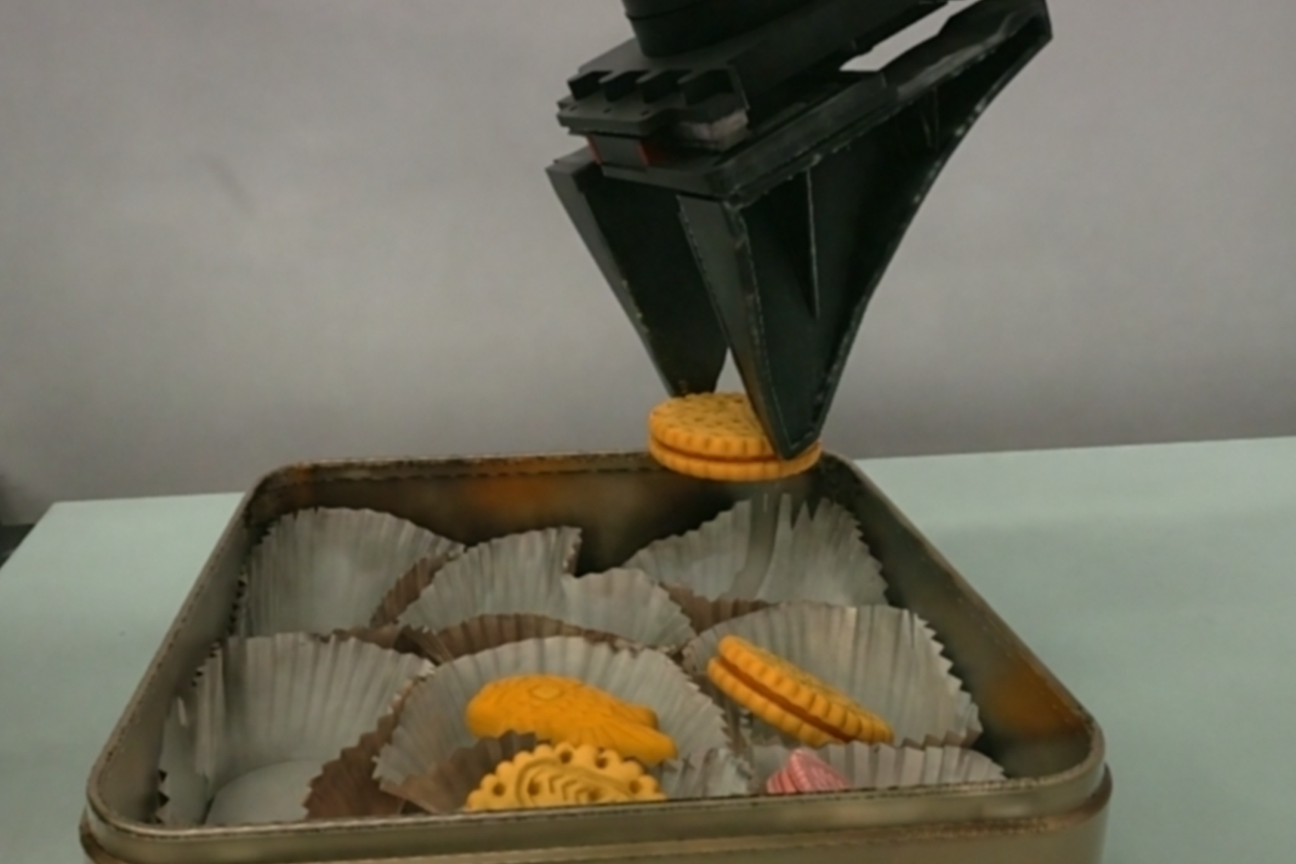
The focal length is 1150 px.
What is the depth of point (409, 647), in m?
0.34
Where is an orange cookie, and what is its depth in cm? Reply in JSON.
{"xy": [824, 716], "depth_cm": 26.7}
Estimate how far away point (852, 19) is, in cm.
26.4
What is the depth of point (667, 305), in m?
0.33
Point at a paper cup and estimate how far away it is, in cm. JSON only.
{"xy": [324, 586], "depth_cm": 36.7}
